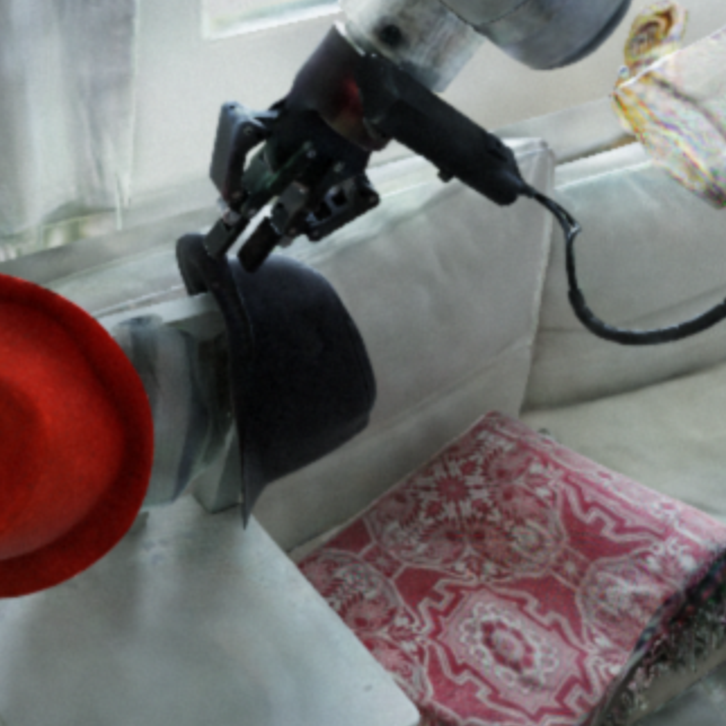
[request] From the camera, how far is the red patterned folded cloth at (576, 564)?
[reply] 1149 mm
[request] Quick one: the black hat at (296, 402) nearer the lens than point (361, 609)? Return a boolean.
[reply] true
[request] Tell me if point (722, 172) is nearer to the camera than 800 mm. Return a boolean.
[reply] false
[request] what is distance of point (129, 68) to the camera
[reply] 1169 mm
